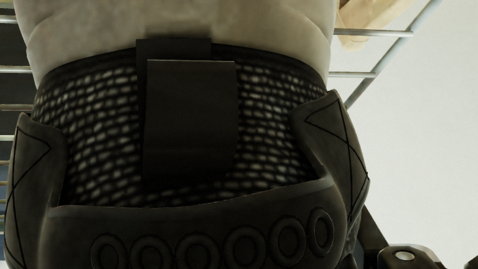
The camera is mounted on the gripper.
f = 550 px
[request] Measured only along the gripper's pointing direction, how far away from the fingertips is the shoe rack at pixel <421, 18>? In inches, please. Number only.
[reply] 1.9
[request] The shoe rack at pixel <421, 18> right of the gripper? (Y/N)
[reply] Y
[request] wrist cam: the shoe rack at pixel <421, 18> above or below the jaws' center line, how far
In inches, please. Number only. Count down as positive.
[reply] -2.4
